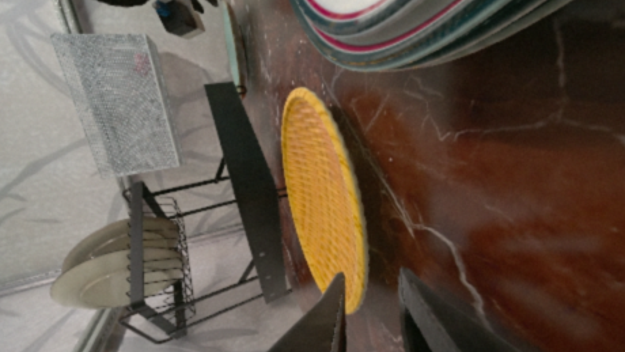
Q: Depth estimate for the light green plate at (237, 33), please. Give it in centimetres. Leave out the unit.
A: 51.7
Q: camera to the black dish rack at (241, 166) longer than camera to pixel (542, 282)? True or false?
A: true
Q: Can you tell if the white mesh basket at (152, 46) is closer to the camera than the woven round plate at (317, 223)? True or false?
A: false
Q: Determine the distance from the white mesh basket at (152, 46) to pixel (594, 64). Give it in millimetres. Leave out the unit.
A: 945
